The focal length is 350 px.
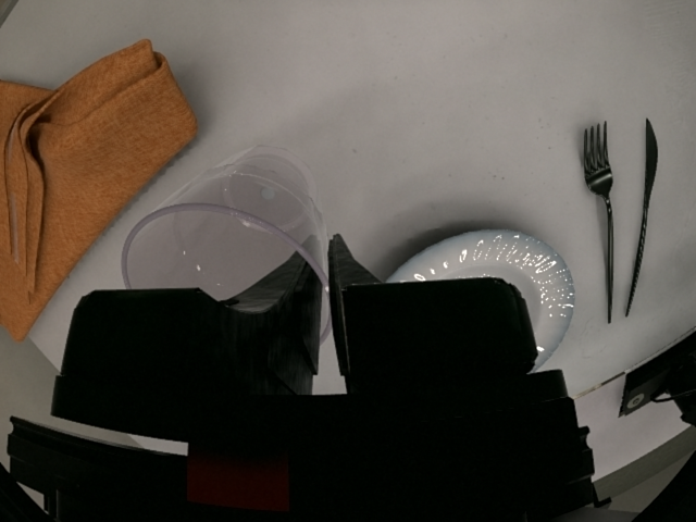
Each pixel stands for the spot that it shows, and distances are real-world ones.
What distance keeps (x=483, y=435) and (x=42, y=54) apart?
1.232 feet

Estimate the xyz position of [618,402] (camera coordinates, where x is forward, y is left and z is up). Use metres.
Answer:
(0.374, -0.399, -0.209)

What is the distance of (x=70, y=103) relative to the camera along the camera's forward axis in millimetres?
145

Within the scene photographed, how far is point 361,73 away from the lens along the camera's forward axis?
0.672ft

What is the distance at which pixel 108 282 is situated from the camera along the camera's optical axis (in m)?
0.293

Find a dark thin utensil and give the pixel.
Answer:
[649,166]

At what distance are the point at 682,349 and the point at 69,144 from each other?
68.5cm

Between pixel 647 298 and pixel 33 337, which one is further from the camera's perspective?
pixel 33 337

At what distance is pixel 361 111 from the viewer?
218 mm

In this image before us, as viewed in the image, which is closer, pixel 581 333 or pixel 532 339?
pixel 532 339

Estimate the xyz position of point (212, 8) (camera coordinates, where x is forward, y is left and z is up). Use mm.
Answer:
(181, 92, 172)

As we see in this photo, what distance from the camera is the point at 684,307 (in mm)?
293

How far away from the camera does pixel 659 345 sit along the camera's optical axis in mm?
323

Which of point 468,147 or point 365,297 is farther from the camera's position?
point 468,147

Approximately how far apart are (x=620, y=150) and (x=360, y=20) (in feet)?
0.749

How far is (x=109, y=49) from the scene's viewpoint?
0.618 ft

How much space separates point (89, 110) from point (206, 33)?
0.100 metres

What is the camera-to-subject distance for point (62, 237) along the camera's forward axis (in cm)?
23.6
